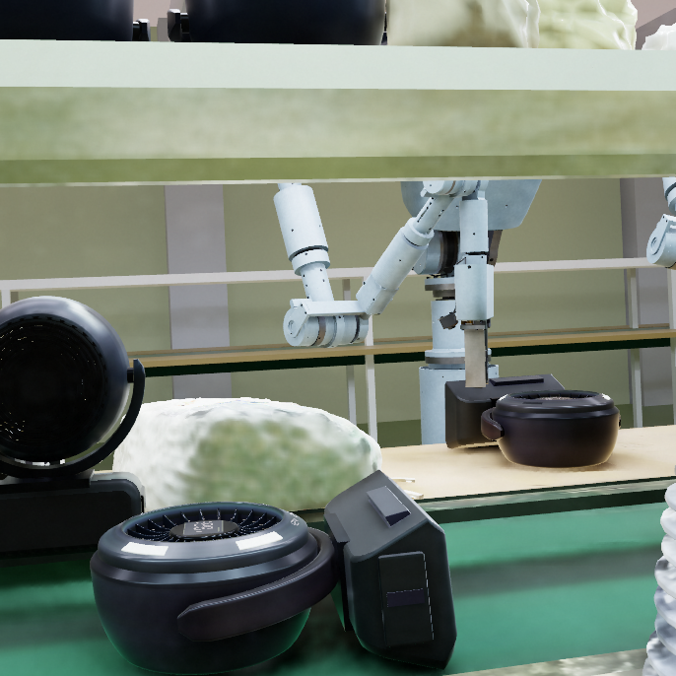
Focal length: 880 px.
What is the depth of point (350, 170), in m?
1.008
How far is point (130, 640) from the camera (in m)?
0.653
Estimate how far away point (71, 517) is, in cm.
91.9
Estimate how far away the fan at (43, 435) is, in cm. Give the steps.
Physical size ~ 26.9 cm
Edges: (39, 296), (47, 555)
Size in the image = sqrt((47 - 39)**2 + (555 - 296)**2) = 259 px
Depth = focal length * physical size / size in the image = 880 * 26.9 / 259 = 91.4 cm
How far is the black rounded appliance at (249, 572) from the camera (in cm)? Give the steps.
Physical size ~ 26.7 cm
Edges: (91, 576), (449, 568)
Size in the image = sqrt((449 - 91)**2 + (576 - 568)**2) = 358 px
Depth = focal length * physical size / size in the image = 880 * 26.7 / 358 = 65.6 cm
